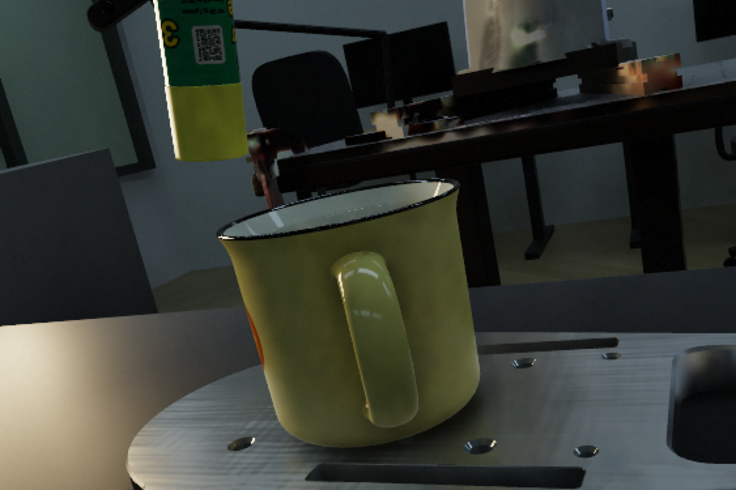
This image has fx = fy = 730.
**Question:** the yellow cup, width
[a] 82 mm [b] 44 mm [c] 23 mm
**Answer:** [a] 82 mm

